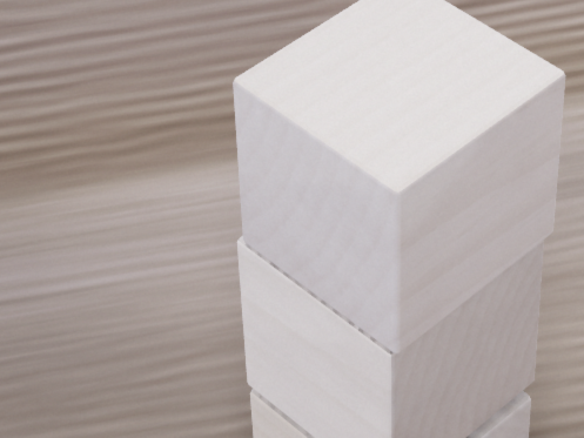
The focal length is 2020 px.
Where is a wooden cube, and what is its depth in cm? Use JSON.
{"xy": [388, 159], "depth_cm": 24.0}
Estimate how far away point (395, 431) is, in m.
0.266
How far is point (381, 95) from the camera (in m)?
0.248
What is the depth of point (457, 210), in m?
0.249
